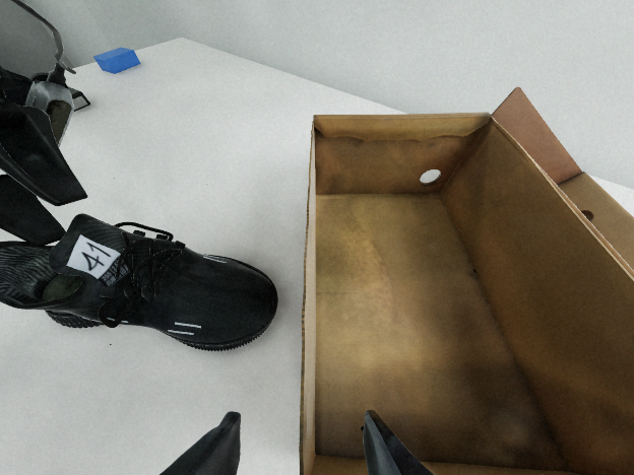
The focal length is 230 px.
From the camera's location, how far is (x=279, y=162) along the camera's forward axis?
42.0 cm

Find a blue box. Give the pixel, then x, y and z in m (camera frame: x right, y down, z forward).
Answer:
[127,59], at (-0.560, -0.526, 0.680)

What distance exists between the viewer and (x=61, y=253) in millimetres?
176

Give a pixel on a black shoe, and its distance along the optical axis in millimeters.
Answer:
(72, 282), 252 millimeters

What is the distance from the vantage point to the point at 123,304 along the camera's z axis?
0.21 metres

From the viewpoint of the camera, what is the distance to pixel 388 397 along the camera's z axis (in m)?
0.21

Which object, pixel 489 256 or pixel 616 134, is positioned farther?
pixel 616 134

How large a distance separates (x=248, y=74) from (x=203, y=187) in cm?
46.6

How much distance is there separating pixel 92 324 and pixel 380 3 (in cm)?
66.5

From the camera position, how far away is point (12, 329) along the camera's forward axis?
0.835ft

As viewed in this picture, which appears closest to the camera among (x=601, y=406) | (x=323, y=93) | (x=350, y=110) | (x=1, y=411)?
(x=601, y=406)

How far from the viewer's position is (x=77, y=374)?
0.23 m

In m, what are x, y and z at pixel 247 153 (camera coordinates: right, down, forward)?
(-0.133, -0.160, 0.438)

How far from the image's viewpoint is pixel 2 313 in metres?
0.27

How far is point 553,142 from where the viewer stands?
302 millimetres

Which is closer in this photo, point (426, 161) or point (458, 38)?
point (426, 161)

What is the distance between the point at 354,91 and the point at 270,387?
0.63m

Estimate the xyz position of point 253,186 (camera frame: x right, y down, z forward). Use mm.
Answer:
(-107, -86, 385)

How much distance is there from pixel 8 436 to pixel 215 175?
364mm
